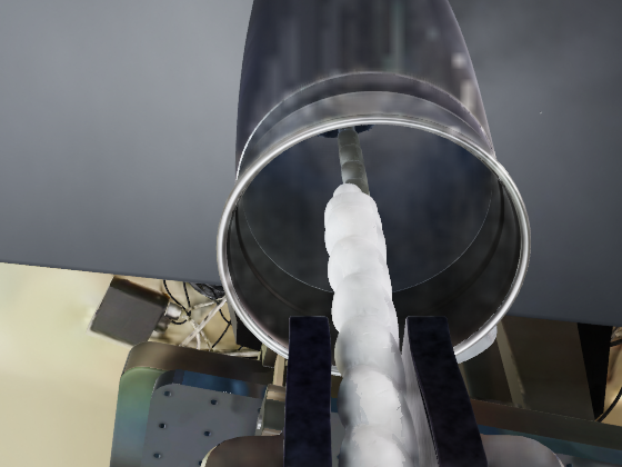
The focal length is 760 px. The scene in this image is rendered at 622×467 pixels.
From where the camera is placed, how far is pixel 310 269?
26.1 cm

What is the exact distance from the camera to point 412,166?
0.327m

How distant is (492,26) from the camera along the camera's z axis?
0.399 metres

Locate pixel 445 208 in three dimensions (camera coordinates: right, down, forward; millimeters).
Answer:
(49, -9, 277)

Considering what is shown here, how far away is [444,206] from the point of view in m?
0.279

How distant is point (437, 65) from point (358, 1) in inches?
1.77

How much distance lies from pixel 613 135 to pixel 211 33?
0.232 meters

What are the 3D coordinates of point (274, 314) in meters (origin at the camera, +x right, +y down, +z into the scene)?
(-0.011, 0.024, 0.225)

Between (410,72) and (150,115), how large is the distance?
0.247m

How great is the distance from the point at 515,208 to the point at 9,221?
0.362 meters

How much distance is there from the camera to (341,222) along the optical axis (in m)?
0.166

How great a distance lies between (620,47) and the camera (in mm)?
405

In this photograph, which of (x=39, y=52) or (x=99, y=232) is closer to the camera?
(x=39, y=52)

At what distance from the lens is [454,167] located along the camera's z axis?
29.2 cm

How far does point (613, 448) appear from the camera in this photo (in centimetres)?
51.6

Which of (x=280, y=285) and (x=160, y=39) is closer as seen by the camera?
(x=280, y=285)

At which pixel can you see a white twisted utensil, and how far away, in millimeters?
(361, 250), 154 millimeters

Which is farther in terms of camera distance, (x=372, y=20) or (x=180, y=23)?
(x=180, y=23)
